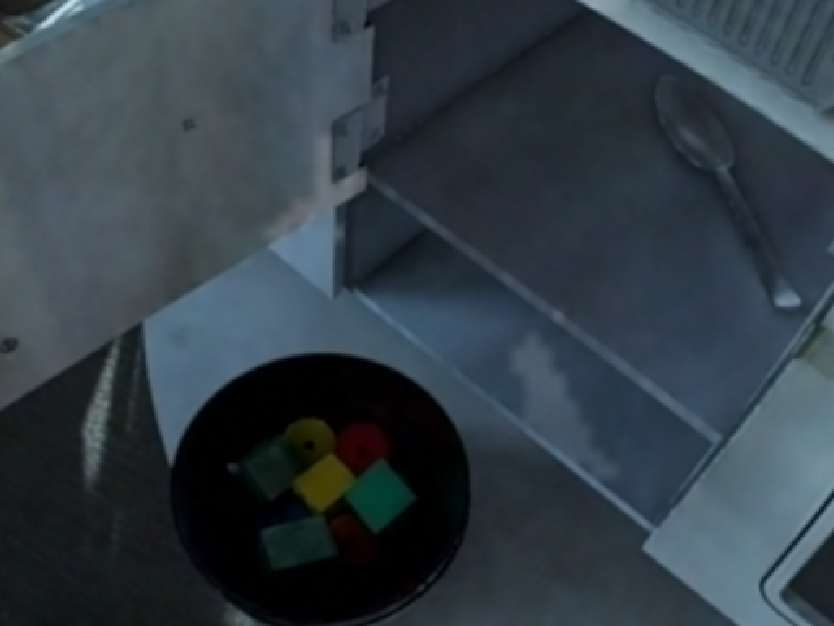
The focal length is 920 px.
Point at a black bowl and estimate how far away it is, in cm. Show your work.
Position in the image: (430, 452)
Opposite edges: (218, 590), (422, 386)
Size in pixels = √((422 - 218)² + (590 - 386)²) = 288 px
True size ≈ 16.8 cm
Distance from the camera = focal length × true size / size in pixels = 920 × 16.8 / 288 = 53.7 cm
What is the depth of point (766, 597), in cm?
45.0
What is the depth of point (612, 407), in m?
0.550
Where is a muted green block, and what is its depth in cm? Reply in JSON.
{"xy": [306, 563], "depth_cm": 50.4}
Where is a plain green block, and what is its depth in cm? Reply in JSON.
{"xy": [387, 495], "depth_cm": 53.7}
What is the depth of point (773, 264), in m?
0.477
